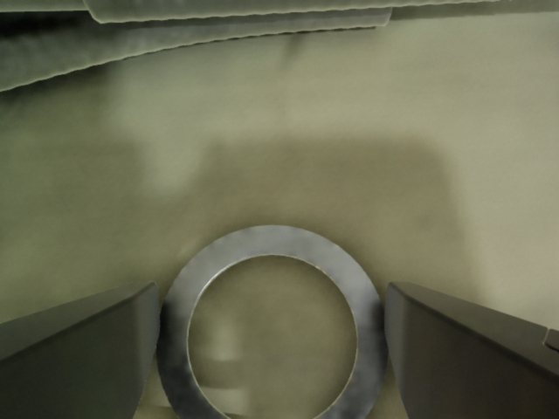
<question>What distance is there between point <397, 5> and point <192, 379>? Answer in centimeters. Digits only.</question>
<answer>9.0</answer>
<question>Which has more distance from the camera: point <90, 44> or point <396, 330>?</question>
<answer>point <90, 44></answer>
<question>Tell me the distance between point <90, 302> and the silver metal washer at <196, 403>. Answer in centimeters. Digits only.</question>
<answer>3.1</answer>
